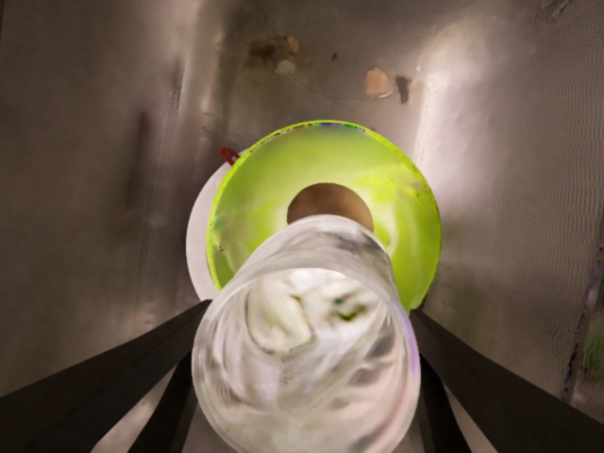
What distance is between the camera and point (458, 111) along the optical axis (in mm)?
271

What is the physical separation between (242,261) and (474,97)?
0.233m

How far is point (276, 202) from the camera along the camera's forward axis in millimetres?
270

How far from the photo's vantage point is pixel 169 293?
0.971 feet

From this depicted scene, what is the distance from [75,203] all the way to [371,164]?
0.202 m

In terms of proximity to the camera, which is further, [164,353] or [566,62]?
[566,62]

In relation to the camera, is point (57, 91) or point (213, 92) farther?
point (213, 92)

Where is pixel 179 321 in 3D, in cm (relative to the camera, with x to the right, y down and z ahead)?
(-3.4, 2.6, 9.3)

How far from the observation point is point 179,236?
0.959ft

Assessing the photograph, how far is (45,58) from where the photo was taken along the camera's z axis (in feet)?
0.585

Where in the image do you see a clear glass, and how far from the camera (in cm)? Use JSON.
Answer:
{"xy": [337, 307], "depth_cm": 20.3}

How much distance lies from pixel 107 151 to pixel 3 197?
77 millimetres

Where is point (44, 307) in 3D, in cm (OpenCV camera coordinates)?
(-15.5, 4.9, 20.7)

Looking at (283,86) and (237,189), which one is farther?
(283,86)

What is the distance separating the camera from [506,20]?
23.9cm

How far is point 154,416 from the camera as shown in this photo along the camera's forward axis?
0.305 feet

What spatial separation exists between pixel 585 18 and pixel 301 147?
0.189m

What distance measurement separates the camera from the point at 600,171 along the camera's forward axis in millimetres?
161
